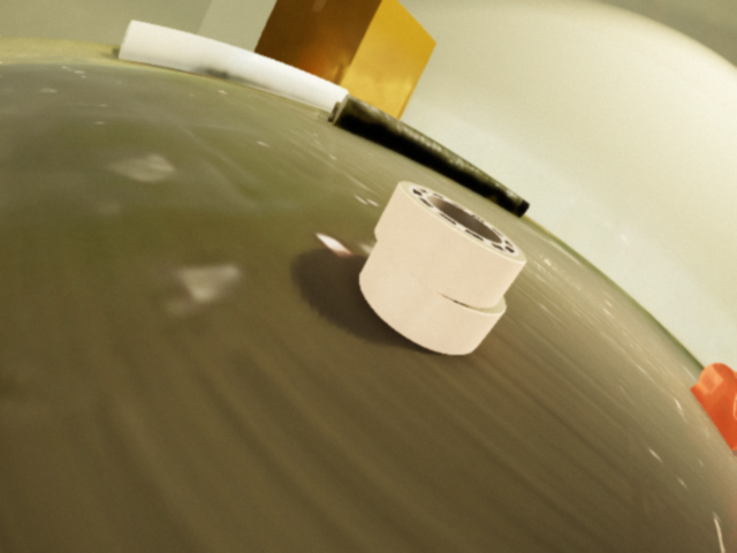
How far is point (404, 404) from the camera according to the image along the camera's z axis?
0.213 feet

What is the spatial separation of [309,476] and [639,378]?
0.217 metres

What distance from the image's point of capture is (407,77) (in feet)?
2.823

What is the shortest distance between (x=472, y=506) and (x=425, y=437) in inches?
0.66

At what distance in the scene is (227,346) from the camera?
0.186 ft

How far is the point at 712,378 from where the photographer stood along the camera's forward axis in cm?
19.7

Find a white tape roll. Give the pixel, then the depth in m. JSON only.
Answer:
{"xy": [469, 274], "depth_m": 0.076}

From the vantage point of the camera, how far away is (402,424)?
0.060m

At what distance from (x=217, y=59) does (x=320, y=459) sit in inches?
23.73

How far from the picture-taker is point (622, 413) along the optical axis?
10.6cm

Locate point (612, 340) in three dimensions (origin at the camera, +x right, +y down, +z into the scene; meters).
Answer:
(0.175, 0.046, 0.194)

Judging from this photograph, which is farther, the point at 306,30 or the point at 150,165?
the point at 306,30

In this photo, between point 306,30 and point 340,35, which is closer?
point 340,35

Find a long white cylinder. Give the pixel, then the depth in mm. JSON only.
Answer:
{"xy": [171, 48], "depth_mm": 372}

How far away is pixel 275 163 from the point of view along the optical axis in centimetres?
16.7

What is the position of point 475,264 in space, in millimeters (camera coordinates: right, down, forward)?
(25, -3, 75)

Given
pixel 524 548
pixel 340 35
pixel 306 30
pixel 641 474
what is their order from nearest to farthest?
1. pixel 524 548
2. pixel 641 474
3. pixel 340 35
4. pixel 306 30

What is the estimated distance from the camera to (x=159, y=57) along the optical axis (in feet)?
1.218

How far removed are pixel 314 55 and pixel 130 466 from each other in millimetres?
927

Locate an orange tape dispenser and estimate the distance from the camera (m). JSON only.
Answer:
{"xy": [722, 380], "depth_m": 0.183}
